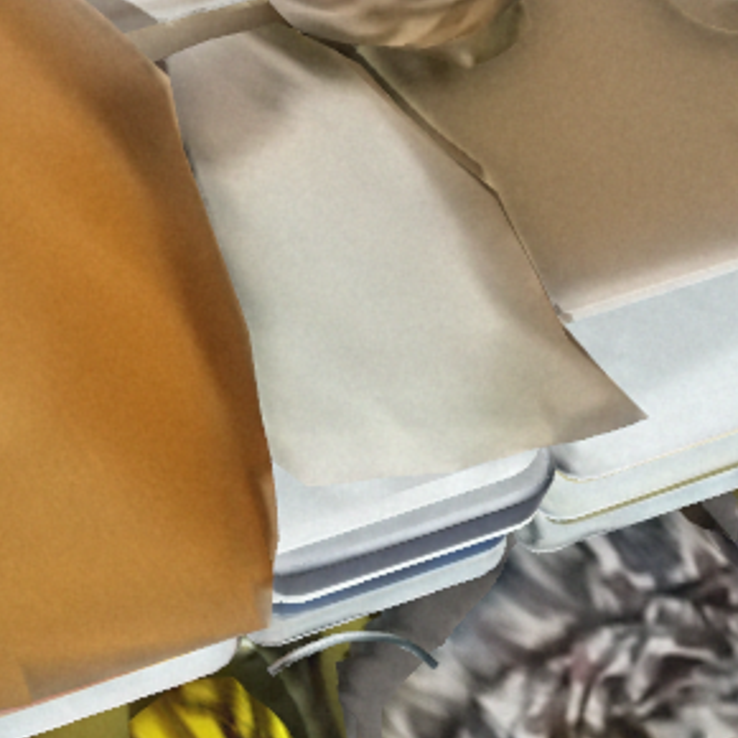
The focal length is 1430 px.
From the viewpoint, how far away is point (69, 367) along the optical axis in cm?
33.1

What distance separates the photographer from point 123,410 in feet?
1.088

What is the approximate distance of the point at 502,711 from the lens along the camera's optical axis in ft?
2.029

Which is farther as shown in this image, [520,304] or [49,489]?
[520,304]

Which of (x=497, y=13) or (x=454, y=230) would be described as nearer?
(x=454, y=230)

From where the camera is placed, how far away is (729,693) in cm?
62.3

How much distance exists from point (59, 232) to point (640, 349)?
0.245 m

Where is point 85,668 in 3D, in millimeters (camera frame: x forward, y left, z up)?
(326, 64, -67)

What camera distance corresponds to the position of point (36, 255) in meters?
0.333

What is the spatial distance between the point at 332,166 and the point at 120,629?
12.4 centimetres

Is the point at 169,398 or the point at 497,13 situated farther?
the point at 497,13

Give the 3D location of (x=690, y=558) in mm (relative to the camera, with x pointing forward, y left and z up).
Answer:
(622, -140, -82)

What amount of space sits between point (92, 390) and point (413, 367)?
0.076m

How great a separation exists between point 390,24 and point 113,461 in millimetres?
132

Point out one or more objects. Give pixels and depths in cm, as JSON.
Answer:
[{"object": "off-white angular slab", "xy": [395, 380], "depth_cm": 34.2}]

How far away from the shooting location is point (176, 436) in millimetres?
333

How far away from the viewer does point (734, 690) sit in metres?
0.623

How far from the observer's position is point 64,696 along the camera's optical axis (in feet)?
1.905
